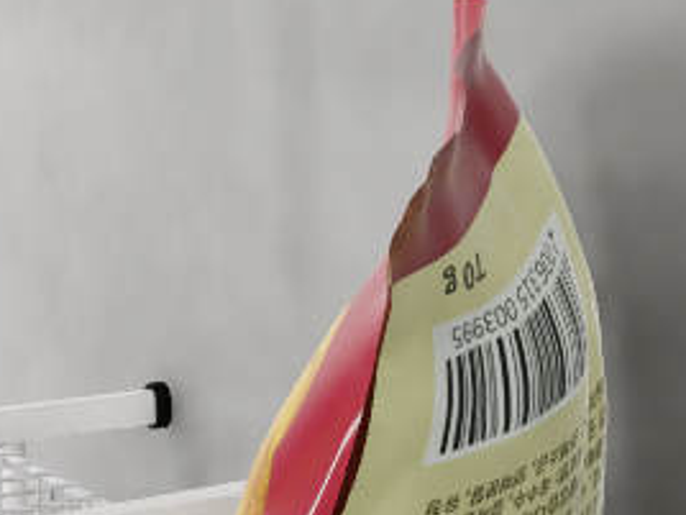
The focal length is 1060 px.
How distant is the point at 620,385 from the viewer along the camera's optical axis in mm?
253

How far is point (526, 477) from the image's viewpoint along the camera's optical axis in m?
0.169

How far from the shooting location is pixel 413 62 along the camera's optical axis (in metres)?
0.321

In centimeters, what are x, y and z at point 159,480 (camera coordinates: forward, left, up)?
(53.1, 8.8, -10.6)

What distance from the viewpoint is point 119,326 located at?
22.78 inches

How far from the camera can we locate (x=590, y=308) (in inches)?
7.36

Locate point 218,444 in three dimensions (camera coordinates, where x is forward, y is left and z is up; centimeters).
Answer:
(46.7, 5.2, -7.8)

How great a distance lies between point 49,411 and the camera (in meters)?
0.488

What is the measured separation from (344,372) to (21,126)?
65.2 cm

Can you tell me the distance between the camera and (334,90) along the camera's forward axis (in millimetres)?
365

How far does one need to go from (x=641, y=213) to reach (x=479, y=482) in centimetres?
10.4

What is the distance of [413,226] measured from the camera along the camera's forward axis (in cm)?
12.3

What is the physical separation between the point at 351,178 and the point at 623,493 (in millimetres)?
146

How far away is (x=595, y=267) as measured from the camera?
25.8cm

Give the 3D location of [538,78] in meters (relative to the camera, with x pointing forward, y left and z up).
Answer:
(0.271, -0.051, 0.047)

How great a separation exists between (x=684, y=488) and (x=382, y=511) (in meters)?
0.110
